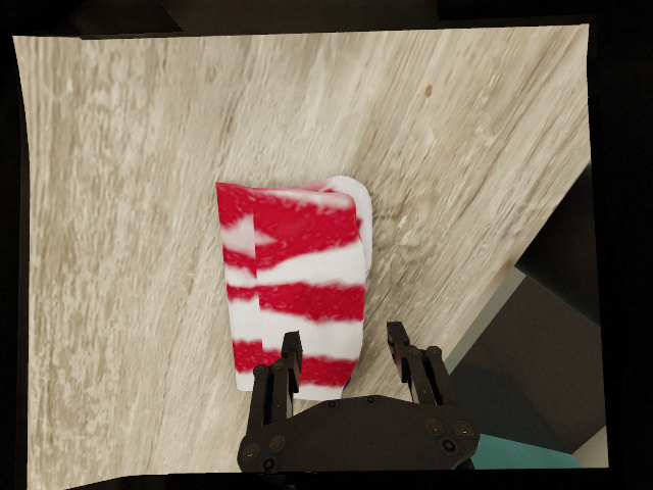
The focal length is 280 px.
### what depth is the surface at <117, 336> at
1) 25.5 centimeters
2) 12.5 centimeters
1

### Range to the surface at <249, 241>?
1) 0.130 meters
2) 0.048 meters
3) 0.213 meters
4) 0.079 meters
3

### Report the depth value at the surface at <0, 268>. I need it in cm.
1.2 centimeters

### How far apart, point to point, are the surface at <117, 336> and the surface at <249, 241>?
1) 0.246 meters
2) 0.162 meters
2

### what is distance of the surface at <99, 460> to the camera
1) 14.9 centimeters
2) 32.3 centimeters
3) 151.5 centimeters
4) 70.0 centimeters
2

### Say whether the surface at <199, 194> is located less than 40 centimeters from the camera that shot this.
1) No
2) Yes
2

